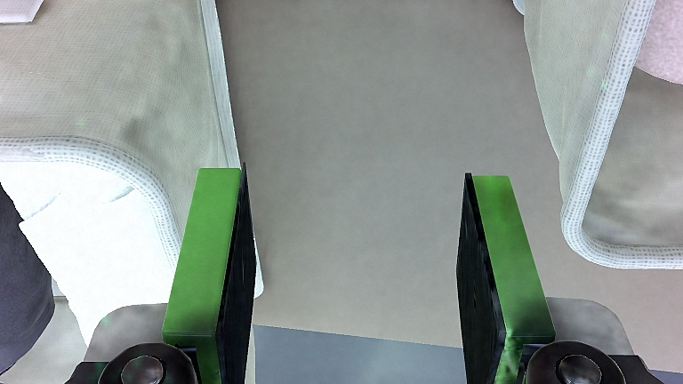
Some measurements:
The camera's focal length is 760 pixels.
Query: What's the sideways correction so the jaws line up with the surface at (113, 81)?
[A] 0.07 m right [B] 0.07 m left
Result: [B] 0.07 m left
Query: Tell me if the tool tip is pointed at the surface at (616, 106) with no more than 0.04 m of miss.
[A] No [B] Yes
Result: [A] No
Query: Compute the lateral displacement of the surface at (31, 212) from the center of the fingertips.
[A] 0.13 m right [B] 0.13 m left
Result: [B] 0.13 m left
